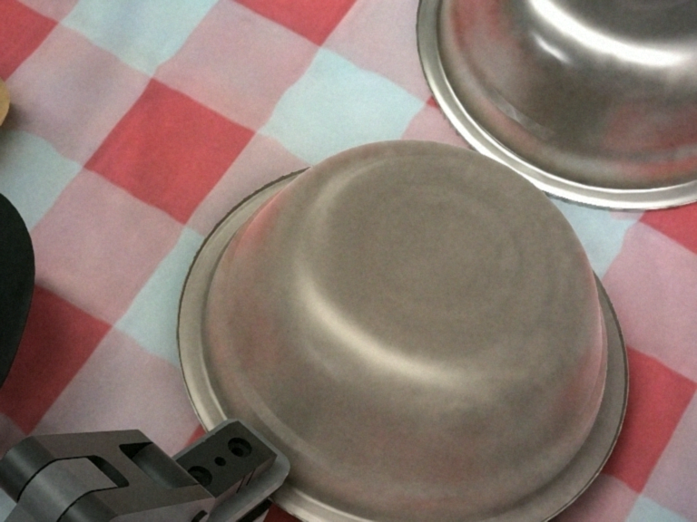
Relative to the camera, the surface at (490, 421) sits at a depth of 351 millimeters.
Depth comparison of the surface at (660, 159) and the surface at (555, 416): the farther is the surface at (660, 159).
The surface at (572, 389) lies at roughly 366 millimeters from the camera.
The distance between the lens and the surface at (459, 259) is 367 millimeters.
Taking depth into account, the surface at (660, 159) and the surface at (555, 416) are 108 millimeters apart.
